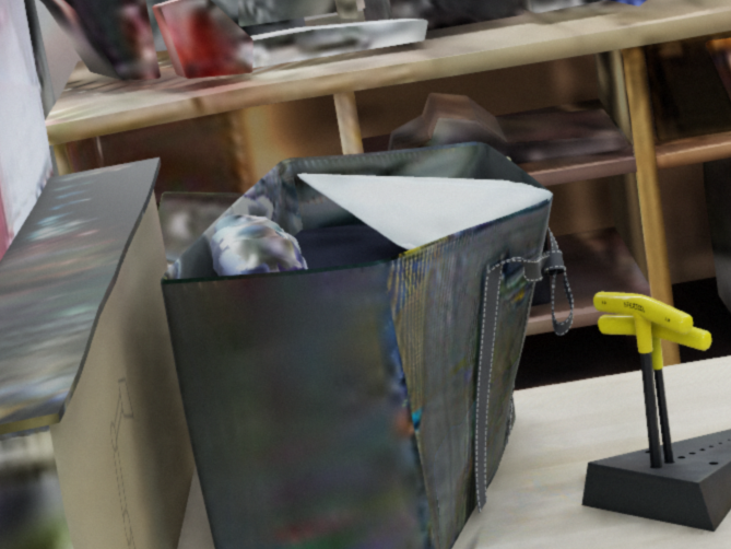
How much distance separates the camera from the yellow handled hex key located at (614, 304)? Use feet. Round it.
7 feet.
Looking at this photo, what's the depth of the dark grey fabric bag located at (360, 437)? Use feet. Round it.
6 feet.
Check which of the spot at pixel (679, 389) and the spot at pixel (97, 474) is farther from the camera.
The spot at pixel (679, 389).
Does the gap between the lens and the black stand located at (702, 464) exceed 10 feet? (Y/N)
N.
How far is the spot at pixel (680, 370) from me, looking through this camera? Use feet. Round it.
8 feet.
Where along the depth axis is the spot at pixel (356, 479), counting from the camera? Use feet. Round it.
6 feet.
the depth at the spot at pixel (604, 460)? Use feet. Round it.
7 feet.
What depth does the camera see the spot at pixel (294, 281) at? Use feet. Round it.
6 feet.
